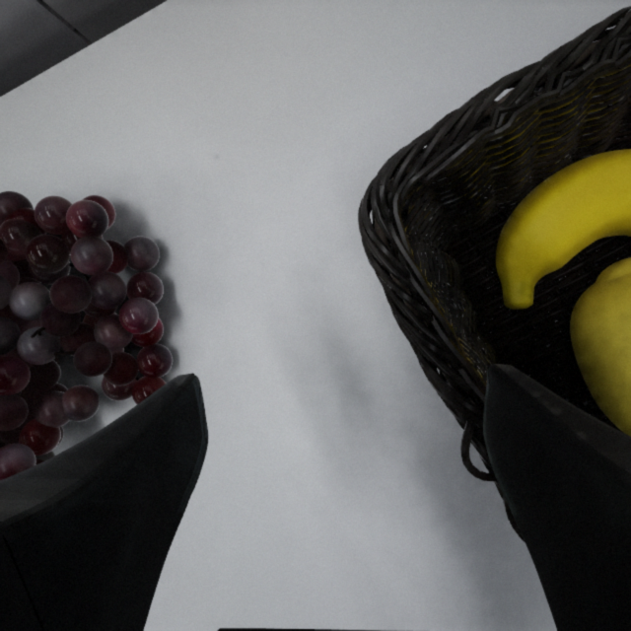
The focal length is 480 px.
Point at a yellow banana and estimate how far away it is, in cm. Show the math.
Pixel: (571, 219)
Edges: (538, 185), (583, 249)
Span in pixels = √((583 − 538)² + (249 − 185)²) = 78 px
Physical span ≈ 3.3 cm
Depth = focal length × physical span ÷ span in pixels = 480 × 3.3 ÷ 78 = 20.3 cm
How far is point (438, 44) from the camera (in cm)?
24.3
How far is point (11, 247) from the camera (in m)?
0.23
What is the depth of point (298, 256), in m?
0.26
